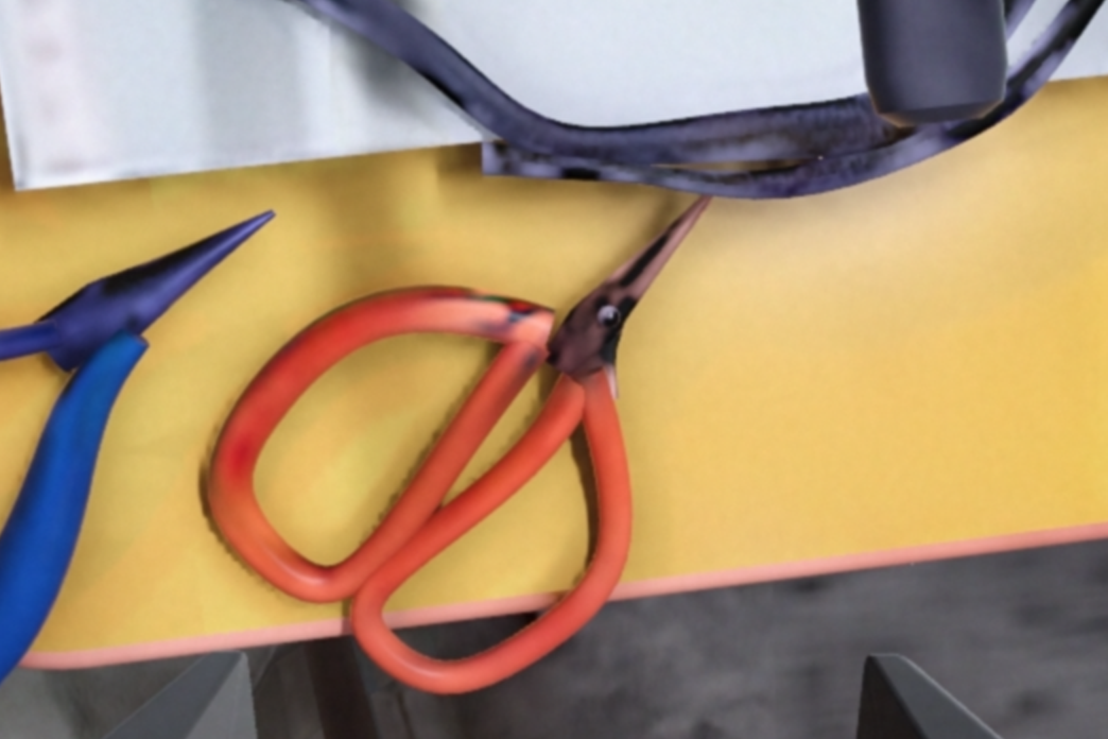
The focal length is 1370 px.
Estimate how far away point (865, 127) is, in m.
0.266
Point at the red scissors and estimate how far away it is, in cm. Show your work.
Pixel: (241, 522)
Edge pixels: (441, 283), (548, 651)
Apparent size = sqrt((548 - 441)**2 + (651 - 283)**2) = 383 px
Real size ~ 8.1 cm
Distance = focal length * real size / apparent size = 1370 * 8.1 / 383 = 29.0 cm
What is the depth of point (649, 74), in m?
0.263
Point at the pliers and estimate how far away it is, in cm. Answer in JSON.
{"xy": [103, 327], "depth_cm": 26.5}
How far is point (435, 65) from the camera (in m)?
0.253
